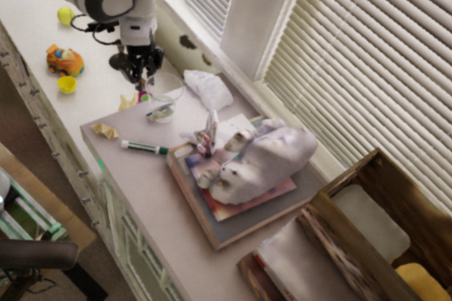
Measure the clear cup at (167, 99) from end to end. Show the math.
Actual span ≈ 10.7 cm
Endpoints: (159, 73), (172, 115)
Span in the image = sqrt((172 - 159)^2 + (115 - 73)^2) = 44 px
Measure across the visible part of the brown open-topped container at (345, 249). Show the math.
Actual span ≈ 21.5 cm
Endpoints: (362, 298), (445, 211)
Span in the image = sqrt((445 - 362)^2 + (298 - 211)^2) = 120 px
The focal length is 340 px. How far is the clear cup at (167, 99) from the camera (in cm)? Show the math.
Depth = focal length * actual span / span in the image = 340 * 10.7 / 44 = 82.7 cm
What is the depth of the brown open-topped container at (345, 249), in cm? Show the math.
Depth = focal length * actual span / span in the image = 340 * 21.5 / 120 = 60.9 cm
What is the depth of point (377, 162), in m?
0.670
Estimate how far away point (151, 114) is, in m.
0.874
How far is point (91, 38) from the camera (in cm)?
131.0
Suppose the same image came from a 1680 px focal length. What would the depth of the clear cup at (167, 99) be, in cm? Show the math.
Depth = focal length * actual span / span in the image = 1680 * 10.7 / 44 = 408.5 cm
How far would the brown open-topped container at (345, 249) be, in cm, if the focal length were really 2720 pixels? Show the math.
Depth = focal length * actual span / span in the image = 2720 * 21.5 / 120 = 487.3 cm
